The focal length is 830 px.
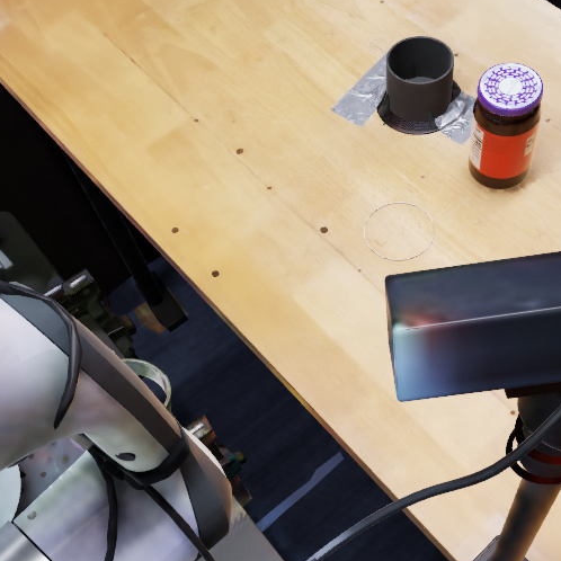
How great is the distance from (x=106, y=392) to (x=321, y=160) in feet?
2.164

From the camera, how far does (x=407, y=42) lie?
1.001 meters

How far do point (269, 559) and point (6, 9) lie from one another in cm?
86.1

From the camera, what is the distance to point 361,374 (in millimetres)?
851

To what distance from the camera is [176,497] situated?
478mm

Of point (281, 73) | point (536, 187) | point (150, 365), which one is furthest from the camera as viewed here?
point (281, 73)

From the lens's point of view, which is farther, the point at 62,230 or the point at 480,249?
the point at 62,230

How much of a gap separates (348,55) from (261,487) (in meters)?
0.940

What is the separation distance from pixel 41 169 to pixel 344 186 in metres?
0.826

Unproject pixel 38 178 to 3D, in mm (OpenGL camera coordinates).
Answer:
(-454, 190, -1622)

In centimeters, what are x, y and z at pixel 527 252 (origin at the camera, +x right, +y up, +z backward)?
(27.0, 3.0, -90.0)

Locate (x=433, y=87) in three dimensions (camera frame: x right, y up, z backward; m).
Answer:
(0.175, 0.220, -0.961)

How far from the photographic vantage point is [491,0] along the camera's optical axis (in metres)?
1.106

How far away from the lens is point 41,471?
0.848 metres

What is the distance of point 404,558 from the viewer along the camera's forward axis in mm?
1574

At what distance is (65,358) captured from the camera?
1.173 ft

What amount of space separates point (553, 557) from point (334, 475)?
3.192ft

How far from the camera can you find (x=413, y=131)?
100.6cm

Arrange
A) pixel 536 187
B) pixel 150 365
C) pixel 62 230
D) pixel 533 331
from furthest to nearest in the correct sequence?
pixel 62 230, pixel 536 187, pixel 150 365, pixel 533 331

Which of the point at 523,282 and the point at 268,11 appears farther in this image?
the point at 268,11

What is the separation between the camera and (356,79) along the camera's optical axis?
106.5 cm

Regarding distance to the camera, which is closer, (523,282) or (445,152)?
(523,282)

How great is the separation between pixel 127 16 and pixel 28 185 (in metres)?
0.541
